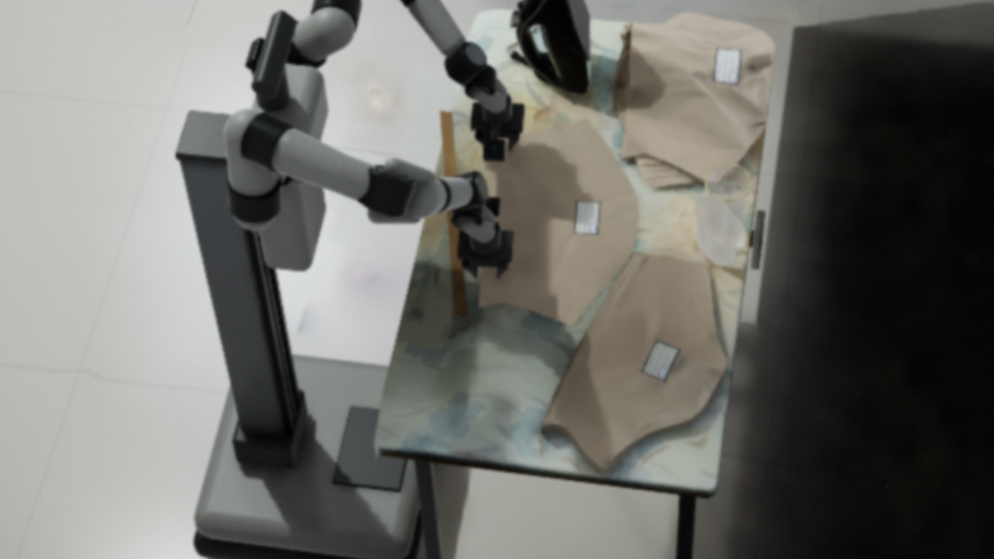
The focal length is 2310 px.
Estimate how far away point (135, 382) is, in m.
5.396
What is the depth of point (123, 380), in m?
5.401
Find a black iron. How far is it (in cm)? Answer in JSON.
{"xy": [561, 31], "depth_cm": 448.6}
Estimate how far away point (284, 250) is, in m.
4.323
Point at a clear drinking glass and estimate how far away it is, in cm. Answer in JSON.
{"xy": [722, 182], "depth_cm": 441.7}
